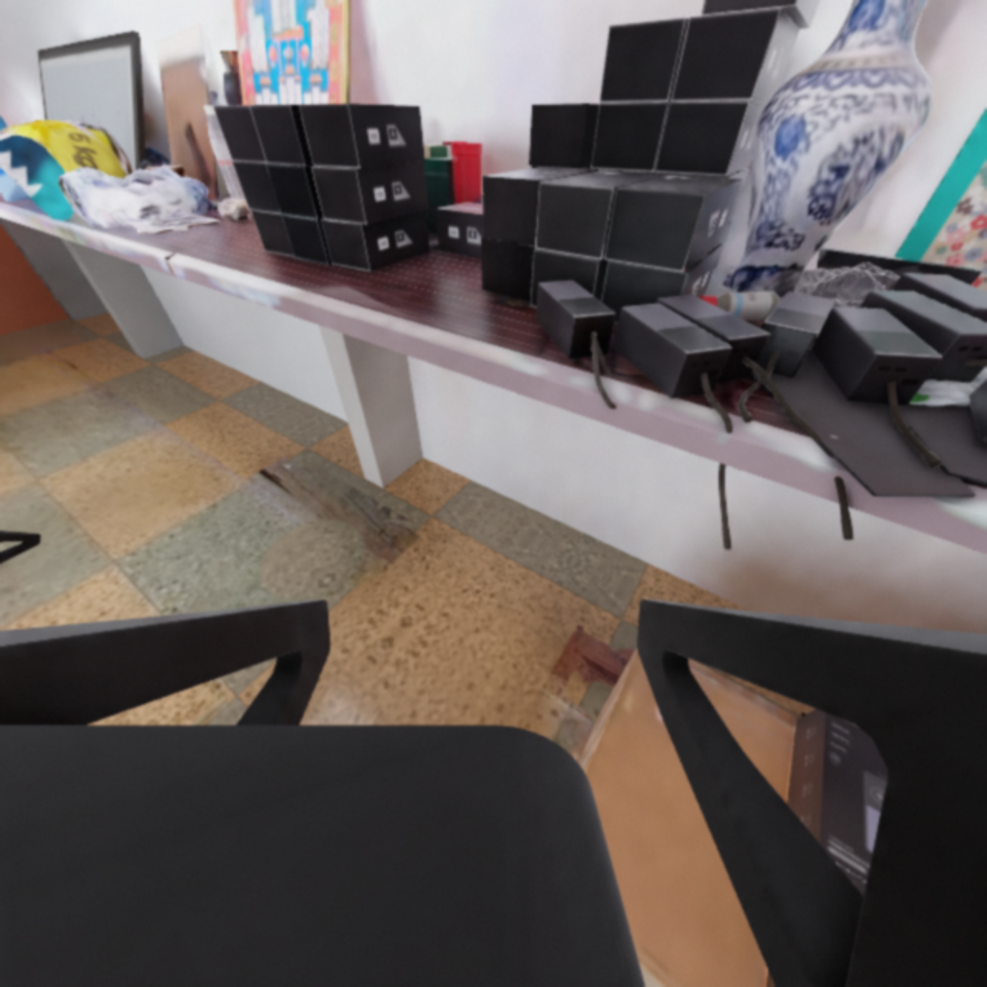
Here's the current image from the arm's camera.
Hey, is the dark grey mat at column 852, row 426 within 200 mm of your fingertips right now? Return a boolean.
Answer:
false
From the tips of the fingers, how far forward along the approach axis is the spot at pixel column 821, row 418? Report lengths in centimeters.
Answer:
about 28 cm
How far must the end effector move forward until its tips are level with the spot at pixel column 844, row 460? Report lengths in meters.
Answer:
about 0.23 m
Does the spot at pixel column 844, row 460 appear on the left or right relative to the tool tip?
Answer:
right
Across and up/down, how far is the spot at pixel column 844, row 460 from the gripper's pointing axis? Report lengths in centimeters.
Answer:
29 cm to the right, 2 cm up
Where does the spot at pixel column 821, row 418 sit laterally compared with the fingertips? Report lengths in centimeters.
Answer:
31 cm to the right
